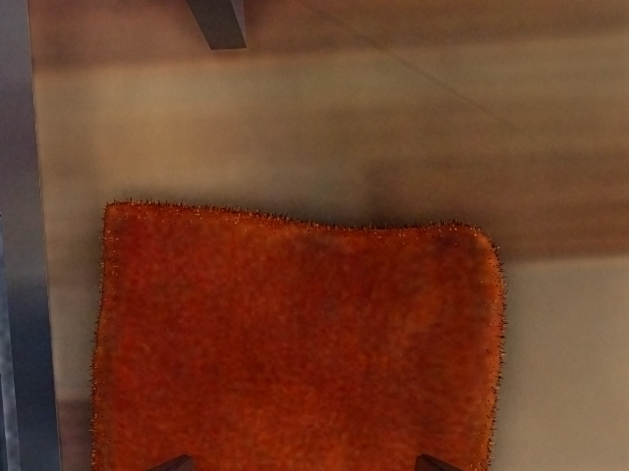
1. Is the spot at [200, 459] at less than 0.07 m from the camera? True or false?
false
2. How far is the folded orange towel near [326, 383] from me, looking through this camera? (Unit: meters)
0.168
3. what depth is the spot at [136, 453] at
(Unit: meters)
0.170
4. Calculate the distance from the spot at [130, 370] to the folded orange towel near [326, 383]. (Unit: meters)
0.051
